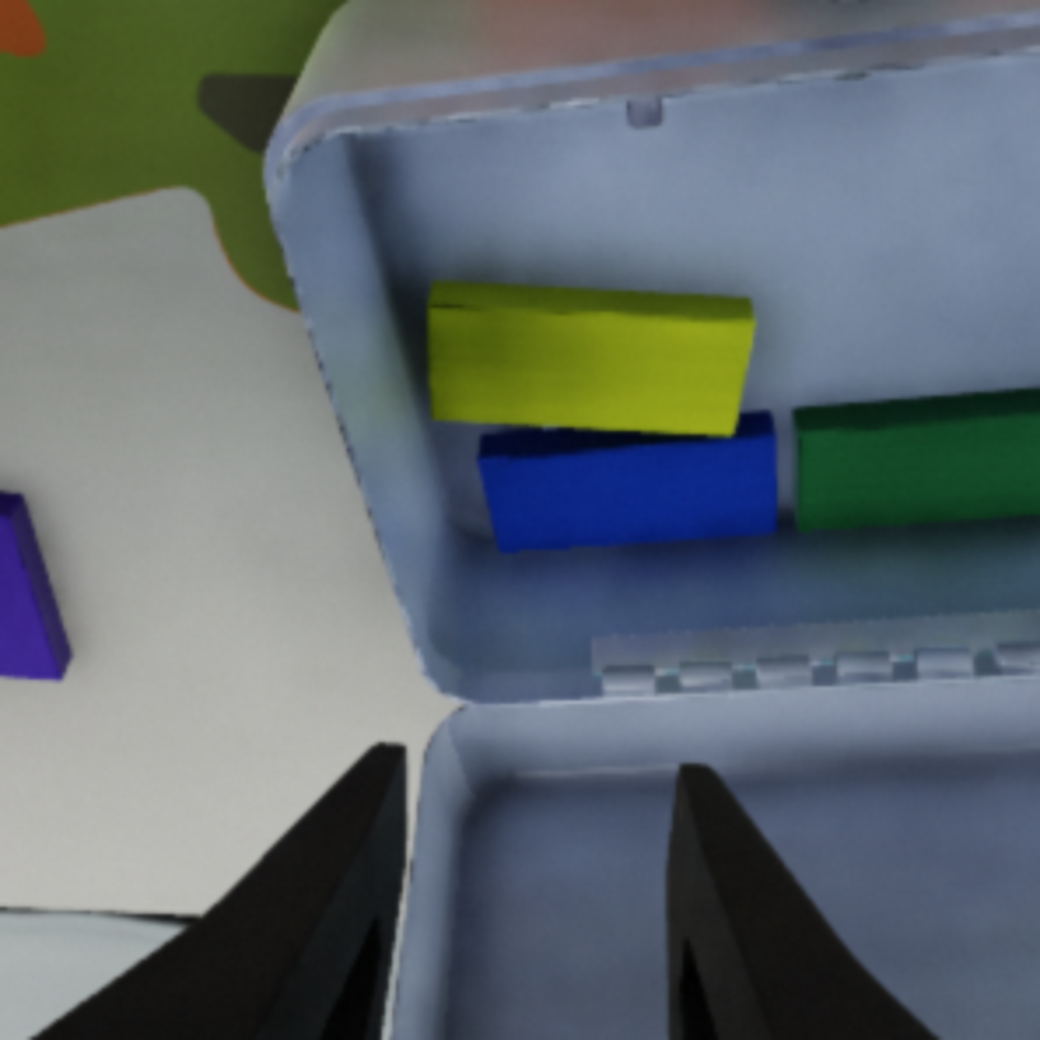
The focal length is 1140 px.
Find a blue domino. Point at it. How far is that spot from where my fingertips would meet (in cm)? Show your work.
Where the fingertips would meet: at (539, 805), depth ≈ 10.8 cm
Blue domino: at (667, 481), depth ≈ 17.2 cm
Ahead = object depth - fingertip depth = 17.2 - 10.8 = 6.4 cm
Right of the fingertips ≈ 1.9 cm
Down from the fingertips ≈ -2.7 cm
Total distance = sqrt(ahead^2 + right^2 + down^2) = sqrt(6.4^2 + 1.9^2 + (-2.7)^2) = 7.2 cm
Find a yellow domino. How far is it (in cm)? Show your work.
Position in the image: (541, 383)
Edge pixels: (428, 349), (748, 366)
Apparent span = sqrt((748 - 428)^2 + (366 - 349)^2) = 320 px
Actual span ≈ 4.5 cm
Distance = focal length * actual span / apparent span = 1140 * 4.5 / 320 = 16.0 cm
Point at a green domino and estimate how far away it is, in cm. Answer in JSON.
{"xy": [863, 453], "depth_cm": 16.7}
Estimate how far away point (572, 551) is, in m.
0.184
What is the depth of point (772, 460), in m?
0.169
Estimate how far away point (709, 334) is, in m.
0.155
